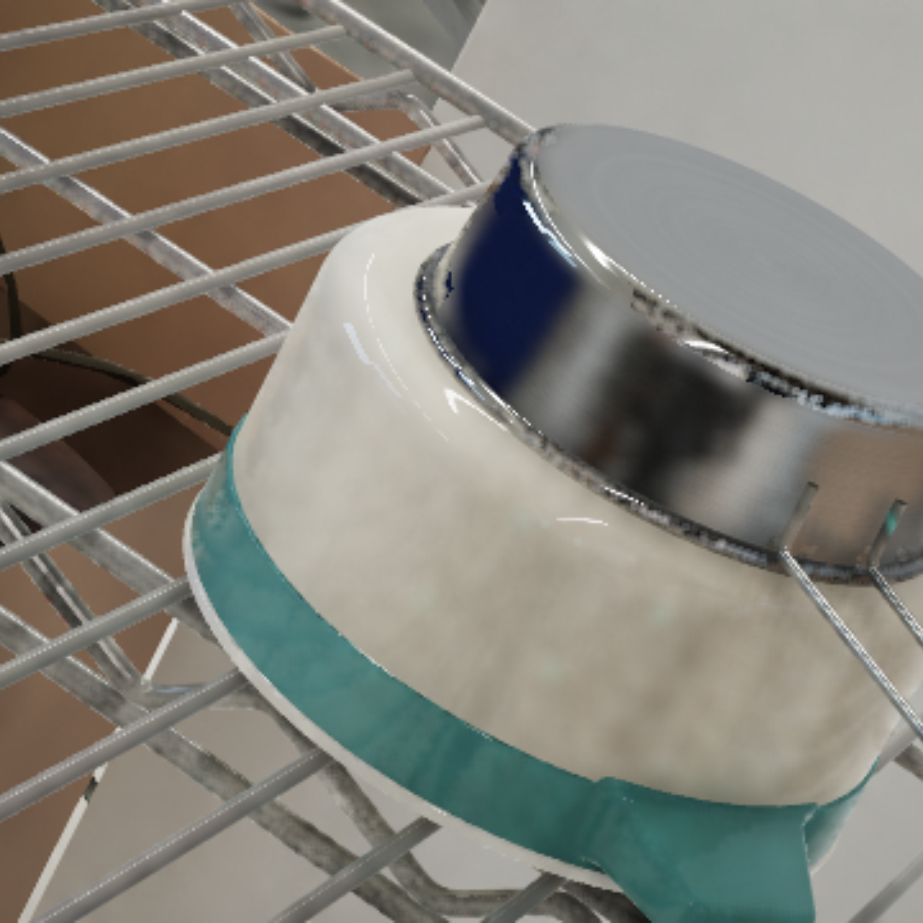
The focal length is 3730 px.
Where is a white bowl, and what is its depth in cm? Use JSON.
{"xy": [403, 547], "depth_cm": 57.5}
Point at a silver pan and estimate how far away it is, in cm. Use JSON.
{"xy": [778, 419], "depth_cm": 56.7}
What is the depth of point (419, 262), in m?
0.61
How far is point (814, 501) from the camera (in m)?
0.57
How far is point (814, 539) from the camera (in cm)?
57.8
